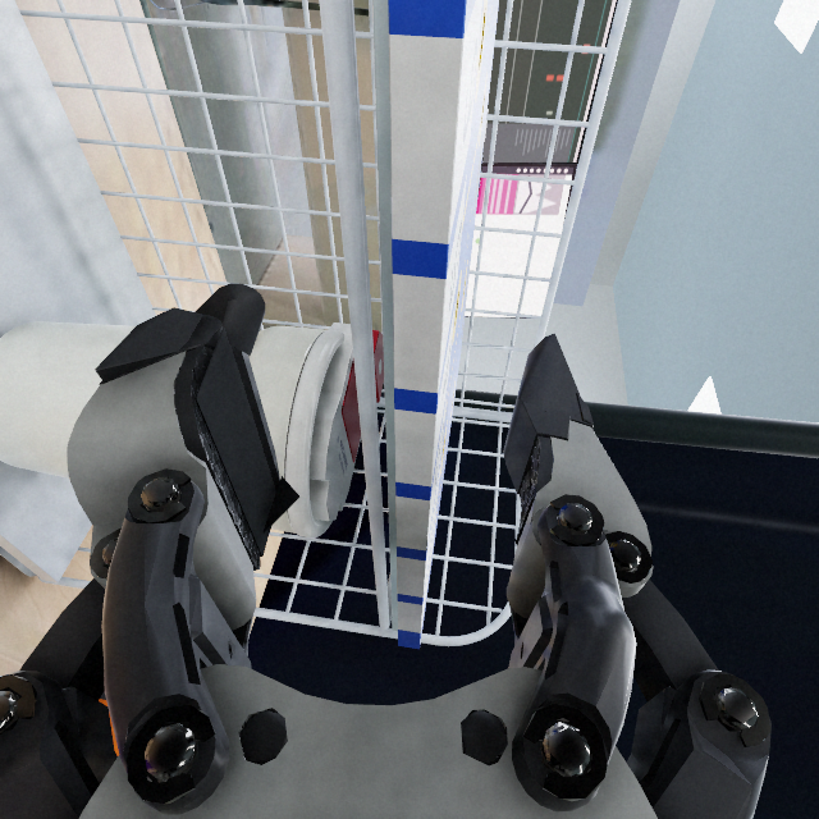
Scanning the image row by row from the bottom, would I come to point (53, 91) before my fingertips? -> no
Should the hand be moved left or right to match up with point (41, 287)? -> left
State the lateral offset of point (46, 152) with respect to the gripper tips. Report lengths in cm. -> left 15.9
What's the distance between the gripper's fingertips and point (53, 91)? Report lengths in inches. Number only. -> 9.1
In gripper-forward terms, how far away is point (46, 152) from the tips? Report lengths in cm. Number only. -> 15.0
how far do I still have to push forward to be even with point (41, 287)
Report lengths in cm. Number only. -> 10.9
